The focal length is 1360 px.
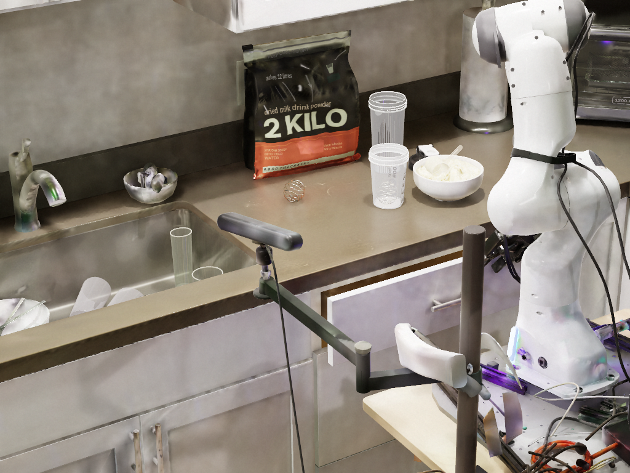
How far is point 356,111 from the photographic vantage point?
333.0 centimetres

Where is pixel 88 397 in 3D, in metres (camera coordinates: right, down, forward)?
(-0.445, 0.317, 2.685)

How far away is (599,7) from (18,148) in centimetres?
158.6

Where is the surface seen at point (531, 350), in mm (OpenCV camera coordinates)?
(408, 214, 2573)

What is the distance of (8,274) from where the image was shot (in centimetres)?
303.2

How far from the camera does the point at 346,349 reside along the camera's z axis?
2.22m

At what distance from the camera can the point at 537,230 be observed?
8.081ft

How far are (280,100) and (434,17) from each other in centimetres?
57.8

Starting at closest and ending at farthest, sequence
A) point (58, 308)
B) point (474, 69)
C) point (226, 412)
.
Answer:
point (226, 412)
point (58, 308)
point (474, 69)

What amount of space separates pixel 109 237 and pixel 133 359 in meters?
0.50

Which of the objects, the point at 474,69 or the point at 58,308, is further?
the point at 474,69

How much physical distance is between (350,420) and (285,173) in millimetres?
636

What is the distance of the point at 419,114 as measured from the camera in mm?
3666

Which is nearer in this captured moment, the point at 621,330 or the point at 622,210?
the point at 621,330

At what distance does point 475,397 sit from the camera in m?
2.25

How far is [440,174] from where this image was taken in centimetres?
317.5

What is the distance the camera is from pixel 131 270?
125.85 inches
